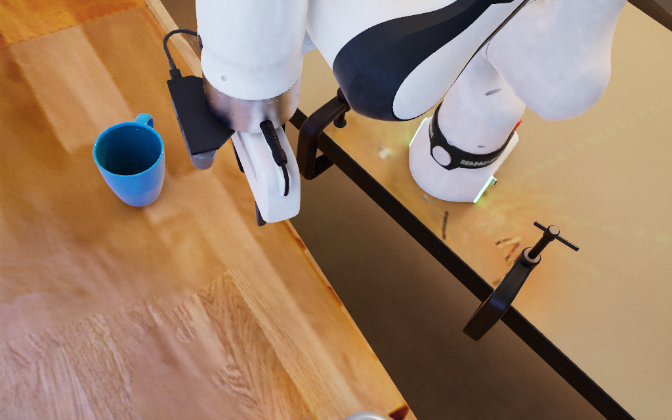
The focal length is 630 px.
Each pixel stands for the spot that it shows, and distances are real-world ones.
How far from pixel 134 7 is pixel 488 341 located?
1230 mm

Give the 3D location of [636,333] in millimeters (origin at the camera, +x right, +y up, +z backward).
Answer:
(453, -186, -942)

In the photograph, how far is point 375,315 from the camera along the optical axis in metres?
1.704

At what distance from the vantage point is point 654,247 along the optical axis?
102.6cm

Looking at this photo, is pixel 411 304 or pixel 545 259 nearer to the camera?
pixel 545 259

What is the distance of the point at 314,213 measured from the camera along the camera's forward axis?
184.3 cm

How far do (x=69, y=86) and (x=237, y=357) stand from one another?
0.469 m

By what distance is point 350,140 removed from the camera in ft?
3.484

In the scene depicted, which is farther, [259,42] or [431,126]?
[431,126]

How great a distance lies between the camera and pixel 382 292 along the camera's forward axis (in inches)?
68.56

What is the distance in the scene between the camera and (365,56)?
45.5cm

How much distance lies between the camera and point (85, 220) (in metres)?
0.790

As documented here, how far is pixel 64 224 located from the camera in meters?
0.783

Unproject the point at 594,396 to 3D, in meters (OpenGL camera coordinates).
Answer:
(0.375, -0.270, -0.909)

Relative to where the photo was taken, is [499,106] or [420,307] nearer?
[499,106]

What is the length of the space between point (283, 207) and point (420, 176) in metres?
0.478

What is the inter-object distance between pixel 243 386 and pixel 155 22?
586mm

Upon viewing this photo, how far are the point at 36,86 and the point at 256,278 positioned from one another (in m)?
0.430

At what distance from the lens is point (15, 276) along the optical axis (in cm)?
74.2

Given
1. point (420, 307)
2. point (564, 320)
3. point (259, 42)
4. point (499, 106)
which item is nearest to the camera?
point (259, 42)

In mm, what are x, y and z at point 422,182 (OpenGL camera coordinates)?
(142, 45, -1023)

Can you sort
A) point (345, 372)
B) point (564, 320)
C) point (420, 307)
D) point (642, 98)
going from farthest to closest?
point (420, 307) → point (642, 98) → point (564, 320) → point (345, 372)

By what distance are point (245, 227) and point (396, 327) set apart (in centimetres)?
97.1
